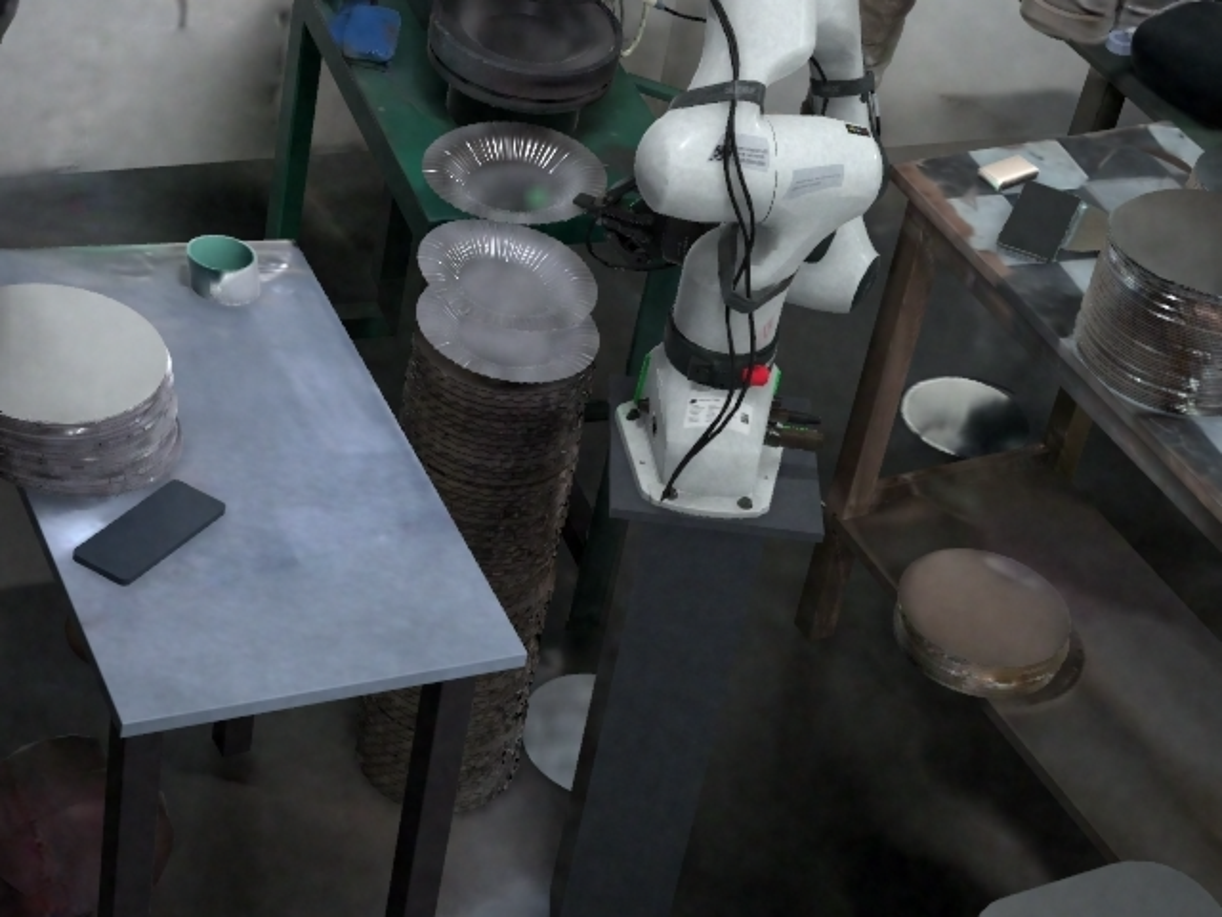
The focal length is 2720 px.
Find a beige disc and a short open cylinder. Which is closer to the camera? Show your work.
Beige disc: at (988, 616), depth ≈ 356.0 cm
Short open cylinder: at (212, 256), depth ≈ 308.2 cm
Comparison: 308.2 < 356.0
Closer: short open cylinder
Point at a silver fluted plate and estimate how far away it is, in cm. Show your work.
Location: (535, 176)
Endpoints: (423, 173), (605, 173)
Apparent size = 605 − 423 = 182 px
Actual size ≈ 21.6 cm
Depth = focal length × actual size ÷ apparent size = 2720 × 21.6 ÷ 182 = 322.8 cm
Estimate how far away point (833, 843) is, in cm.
360.8
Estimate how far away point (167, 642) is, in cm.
252.9
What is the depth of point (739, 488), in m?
2.853
